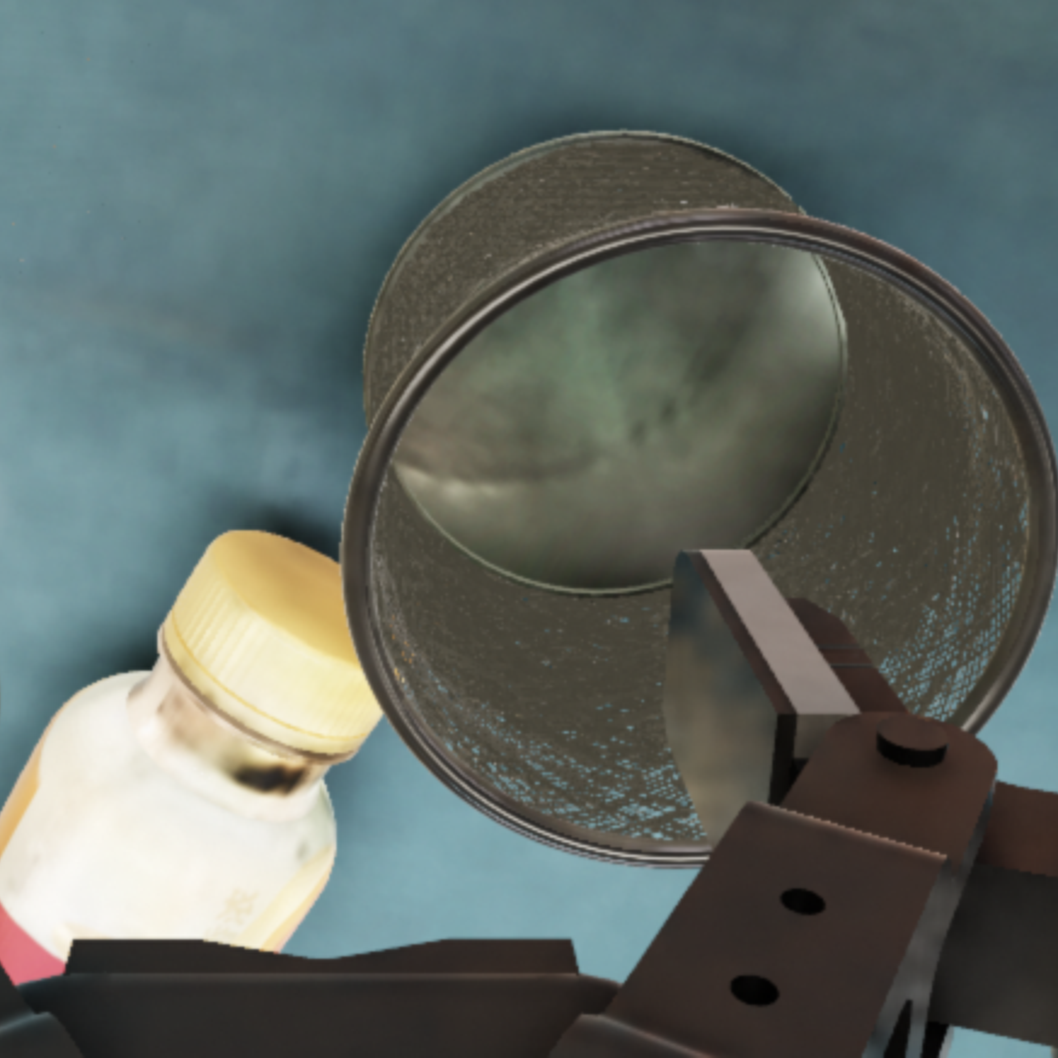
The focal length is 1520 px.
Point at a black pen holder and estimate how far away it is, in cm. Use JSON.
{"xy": [587, 405], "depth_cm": 26.7}
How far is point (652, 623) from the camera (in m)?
0.266
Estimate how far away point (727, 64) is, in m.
0.249
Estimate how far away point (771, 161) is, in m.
0.254
